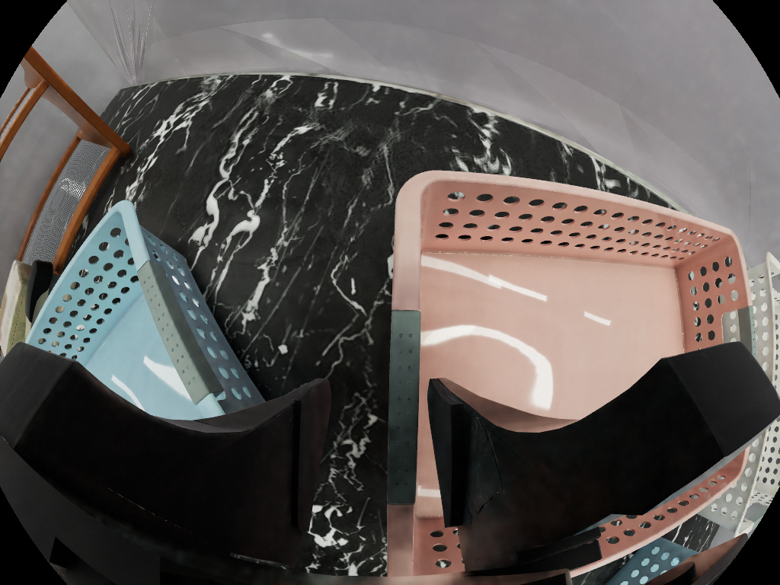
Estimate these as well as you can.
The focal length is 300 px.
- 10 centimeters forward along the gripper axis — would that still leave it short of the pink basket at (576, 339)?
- no
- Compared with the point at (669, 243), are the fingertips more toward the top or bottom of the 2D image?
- The fingertips are nearer the bottom of the 2D image than the point at (669, 243).
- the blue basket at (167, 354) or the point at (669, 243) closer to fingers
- closer: the blue basket at (167, 354)
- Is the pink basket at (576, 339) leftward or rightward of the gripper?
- Looks like right.
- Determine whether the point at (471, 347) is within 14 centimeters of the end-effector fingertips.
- yes
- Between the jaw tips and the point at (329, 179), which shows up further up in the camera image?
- The point at (329, 179) is further up in the camera image.
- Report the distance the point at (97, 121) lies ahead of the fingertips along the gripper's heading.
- Estimated 16.5 centimeters.
